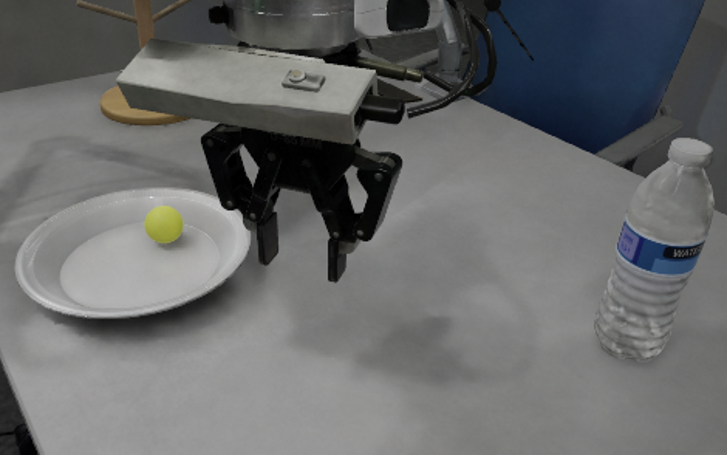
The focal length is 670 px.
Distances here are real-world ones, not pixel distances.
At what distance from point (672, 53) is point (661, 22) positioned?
7.0 centimetres

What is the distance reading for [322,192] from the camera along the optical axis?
45.0 centimetres

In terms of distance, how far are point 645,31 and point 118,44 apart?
1.232 m

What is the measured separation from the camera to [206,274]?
680 millimetres

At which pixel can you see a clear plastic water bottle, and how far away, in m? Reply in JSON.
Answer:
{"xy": [664, 209], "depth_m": 0.511}

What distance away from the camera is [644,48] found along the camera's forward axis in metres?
1.293

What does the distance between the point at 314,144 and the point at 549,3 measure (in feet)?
3.888

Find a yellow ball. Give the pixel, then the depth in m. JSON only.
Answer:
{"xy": [163, 217], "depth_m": 0.701}

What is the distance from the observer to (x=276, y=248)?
1.713 feet

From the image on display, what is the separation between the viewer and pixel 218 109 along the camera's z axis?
344 mm

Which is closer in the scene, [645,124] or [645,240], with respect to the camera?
[645,240]

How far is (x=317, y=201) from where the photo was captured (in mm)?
455

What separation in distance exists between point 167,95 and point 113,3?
147.5 cm

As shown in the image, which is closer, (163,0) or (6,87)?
(6,87)

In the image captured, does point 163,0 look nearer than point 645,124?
No

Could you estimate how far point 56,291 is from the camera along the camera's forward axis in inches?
25.03

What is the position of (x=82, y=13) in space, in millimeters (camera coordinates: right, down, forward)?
(-671, -512, 1616)

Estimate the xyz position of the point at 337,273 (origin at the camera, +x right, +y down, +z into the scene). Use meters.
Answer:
(-0.019, 0.033, 0.493)

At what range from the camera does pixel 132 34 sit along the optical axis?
1.710 meters
